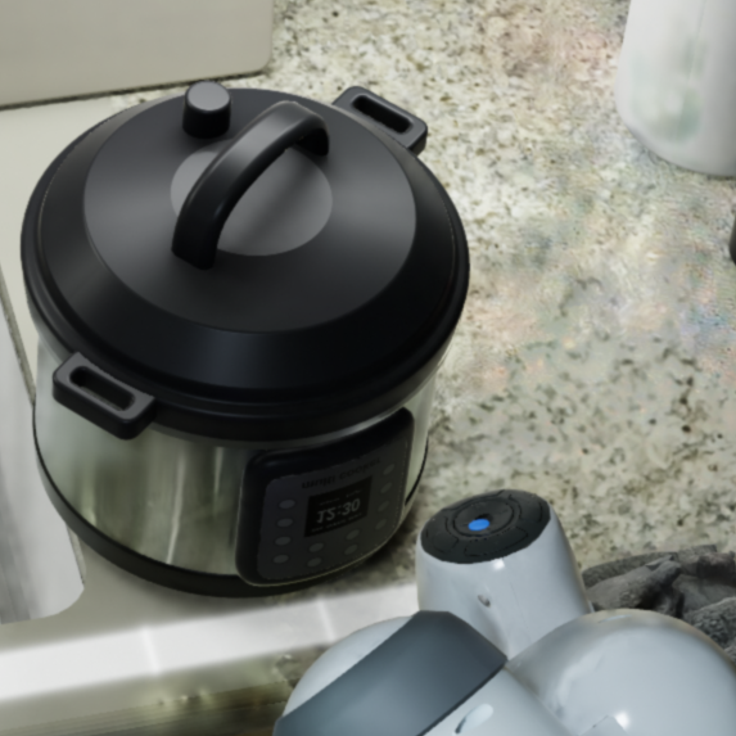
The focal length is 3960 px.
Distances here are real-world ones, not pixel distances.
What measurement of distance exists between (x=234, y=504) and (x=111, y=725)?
161 mm

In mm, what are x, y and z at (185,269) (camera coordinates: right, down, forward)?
(-111, -60, 2415)

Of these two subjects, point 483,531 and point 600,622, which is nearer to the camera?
point 600,622

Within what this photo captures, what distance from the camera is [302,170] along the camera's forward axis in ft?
8.11

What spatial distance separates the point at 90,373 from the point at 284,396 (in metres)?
0.12

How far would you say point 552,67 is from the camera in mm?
2914

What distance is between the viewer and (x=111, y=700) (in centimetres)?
250.2

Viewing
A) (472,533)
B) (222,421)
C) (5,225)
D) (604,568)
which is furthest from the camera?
(5,225)

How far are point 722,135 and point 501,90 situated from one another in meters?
0.17

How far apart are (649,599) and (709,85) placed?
464mm

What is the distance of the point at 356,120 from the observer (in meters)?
2.53

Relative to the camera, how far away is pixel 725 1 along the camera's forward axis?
2728 millimetres

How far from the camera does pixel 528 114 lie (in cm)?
287.9

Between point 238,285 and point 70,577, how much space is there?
317 millimetres

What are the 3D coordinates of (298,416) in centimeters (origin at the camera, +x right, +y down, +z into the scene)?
(-4.2, 3.0, 240.3)

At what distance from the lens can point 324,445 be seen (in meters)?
2.44

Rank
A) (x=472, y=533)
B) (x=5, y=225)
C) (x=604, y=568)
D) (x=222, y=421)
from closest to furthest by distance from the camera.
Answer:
(x=472, y=533), (x=222, y=421), (x=604, y=568), (x=5, y=225)

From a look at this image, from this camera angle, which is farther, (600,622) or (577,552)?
(577,552)

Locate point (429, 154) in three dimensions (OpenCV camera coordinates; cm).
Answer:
(4.4, -15.3, 284.4)

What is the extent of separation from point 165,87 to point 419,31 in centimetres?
20.0

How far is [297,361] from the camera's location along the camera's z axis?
2399 mm

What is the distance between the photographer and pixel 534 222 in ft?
9.21

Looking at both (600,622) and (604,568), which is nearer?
(600,622)
